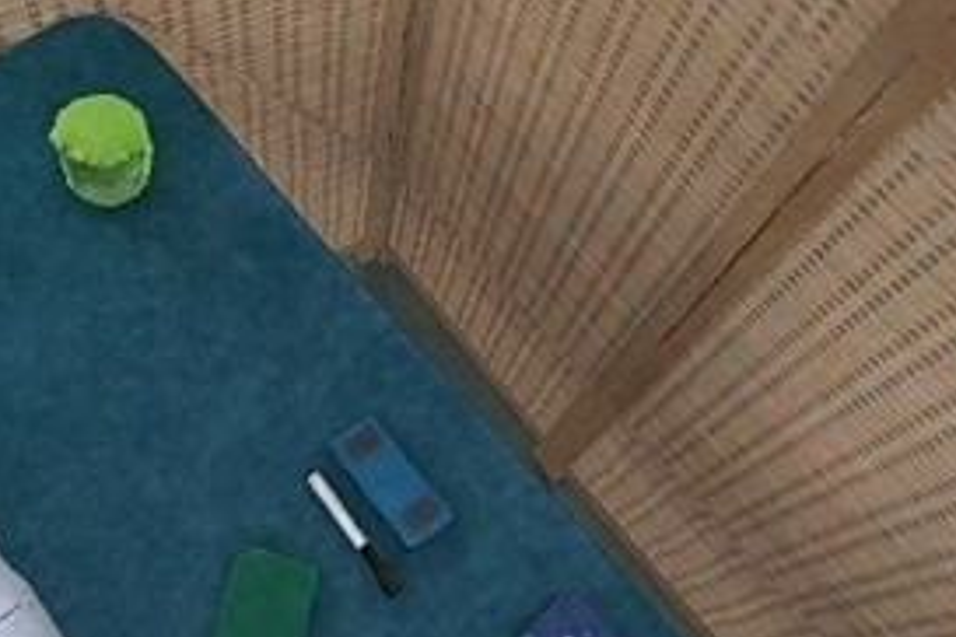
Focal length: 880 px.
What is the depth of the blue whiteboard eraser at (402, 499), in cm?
69.4
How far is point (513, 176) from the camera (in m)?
1.10
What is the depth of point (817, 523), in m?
0.99
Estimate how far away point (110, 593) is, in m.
0.66
